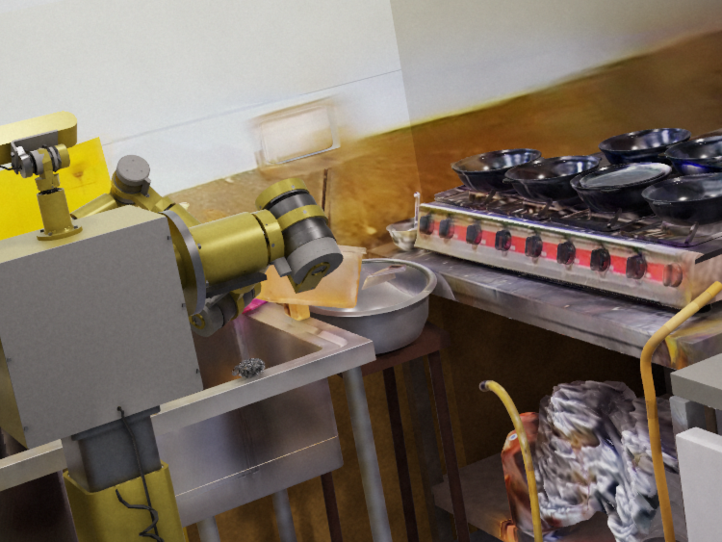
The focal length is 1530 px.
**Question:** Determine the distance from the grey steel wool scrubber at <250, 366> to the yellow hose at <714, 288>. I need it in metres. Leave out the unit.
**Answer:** 0.86

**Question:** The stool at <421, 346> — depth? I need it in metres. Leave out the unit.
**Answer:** 3.29

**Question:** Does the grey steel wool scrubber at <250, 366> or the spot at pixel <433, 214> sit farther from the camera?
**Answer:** spot at pixel <433, 214>

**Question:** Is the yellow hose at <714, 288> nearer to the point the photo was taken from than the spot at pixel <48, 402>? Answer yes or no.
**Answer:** no

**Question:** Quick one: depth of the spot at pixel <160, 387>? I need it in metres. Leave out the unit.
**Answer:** 2.42

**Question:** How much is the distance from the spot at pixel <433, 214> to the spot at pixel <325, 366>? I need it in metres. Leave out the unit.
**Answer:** 0.64

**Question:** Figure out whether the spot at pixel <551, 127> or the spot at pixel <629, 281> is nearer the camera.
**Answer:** spot at pixel <629, 281>

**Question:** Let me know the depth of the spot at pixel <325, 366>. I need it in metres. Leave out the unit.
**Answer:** 2.91

